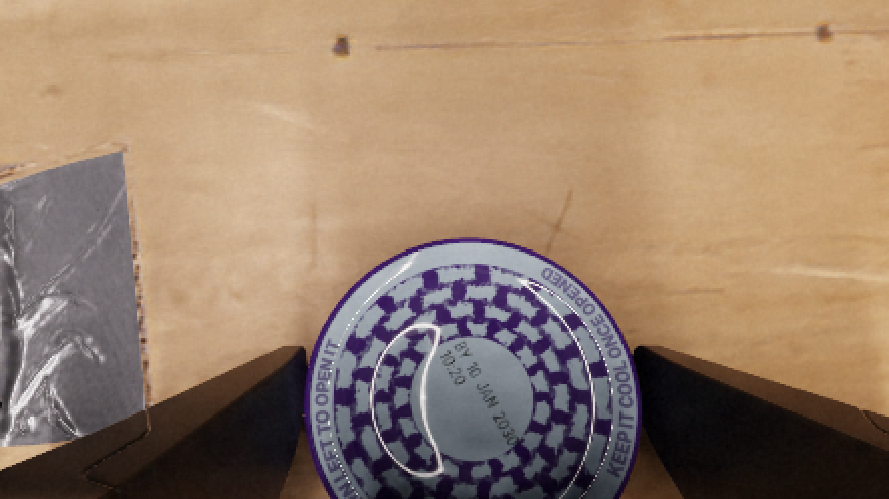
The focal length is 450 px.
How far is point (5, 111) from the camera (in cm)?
11.8
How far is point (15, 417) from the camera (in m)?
0.10
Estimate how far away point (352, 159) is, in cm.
11.6
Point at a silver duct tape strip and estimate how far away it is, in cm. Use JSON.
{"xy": [7, 284], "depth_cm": 10.7}
